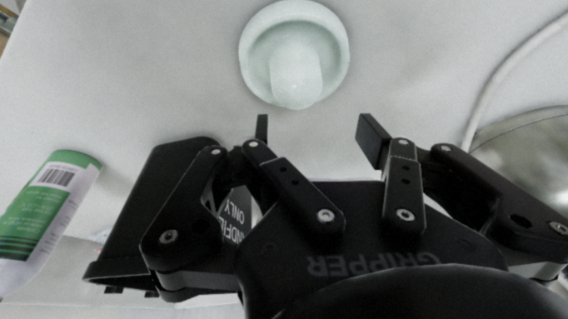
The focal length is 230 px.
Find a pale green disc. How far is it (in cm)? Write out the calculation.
Pixel: (273, 43)
Opposite edges: (239, 54), (349, 54)
Apparent size = 349 - 239 = 110 px
Physical size ≈ 9.6 cm
Depth = focal length × physical size / apparent size = 230 × 9.6 / 110 = 20.1 cm
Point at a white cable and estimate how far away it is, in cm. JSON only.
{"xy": [492, 85], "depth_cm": 24.8}
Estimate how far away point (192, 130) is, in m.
0.307
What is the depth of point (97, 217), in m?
0.534
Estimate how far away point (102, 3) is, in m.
0.186
